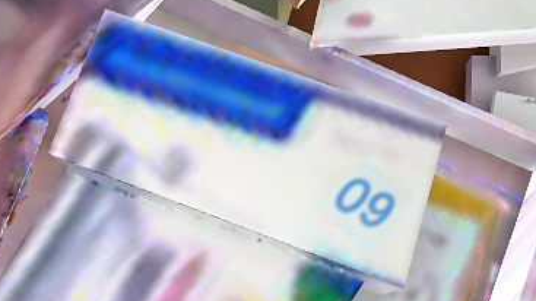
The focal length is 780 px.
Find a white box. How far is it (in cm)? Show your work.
Pixel: (211, 143)
Endpoints: (71, 93), (423, 213)
Apparent size = √((423 − 71)² + (213 − 93)²) = 372 px
Actual size ≈ 9.8 cm
Depth = focal length × actual size ÷ apparent size = 780 × 9.8 ÷ 372 = 20.5 cm
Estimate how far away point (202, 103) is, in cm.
20.8
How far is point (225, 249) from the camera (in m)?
0.204
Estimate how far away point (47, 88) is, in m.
0.223
